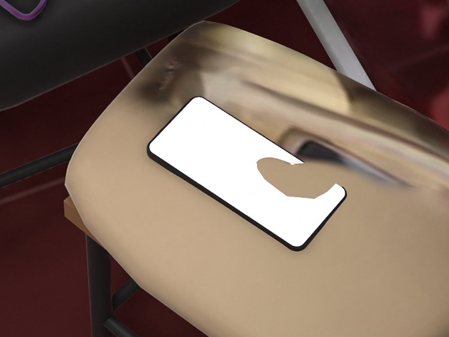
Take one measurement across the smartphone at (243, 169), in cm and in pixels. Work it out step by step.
Real size ~ 16.2 cm
Opposite edges: (168, 121), (325, 223)
Size in the image = sqrt((325 - 168)**2 + (223 - 121)**2) = 187 px
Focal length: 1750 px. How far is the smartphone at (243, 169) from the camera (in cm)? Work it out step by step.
Depth = focal length * real size / size in the image = 1750 * 16.2 / 187 = 151.6 cm
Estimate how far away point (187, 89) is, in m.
1.51
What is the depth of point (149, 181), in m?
1.46
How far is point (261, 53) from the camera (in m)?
1.54
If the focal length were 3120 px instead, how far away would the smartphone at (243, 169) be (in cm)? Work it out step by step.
Depth = focal length * real size / size in the image = 3120 * 16.2 / 187 = 270.3 cm
